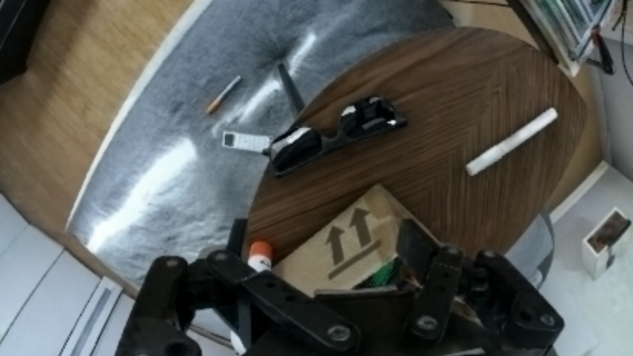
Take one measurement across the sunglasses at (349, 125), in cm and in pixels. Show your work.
True size ≈ 12.8 cm
Edges: (269, 158), (394, 107)
Size in pixels = √((394 - 269)² + (158 - 107)²) = 135 px
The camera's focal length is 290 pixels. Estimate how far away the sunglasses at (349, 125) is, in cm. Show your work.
Distance = focal length × true size / size in pixels = 290 × 12.8 / 135 = 27.5 cm
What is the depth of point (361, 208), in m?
0.294
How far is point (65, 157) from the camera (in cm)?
139.2
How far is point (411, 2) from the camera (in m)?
0.605
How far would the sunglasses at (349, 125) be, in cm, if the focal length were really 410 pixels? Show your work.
Distance = focal length × true size / size in pixels = 410 × 12.8 / 135 = 38.9 cm
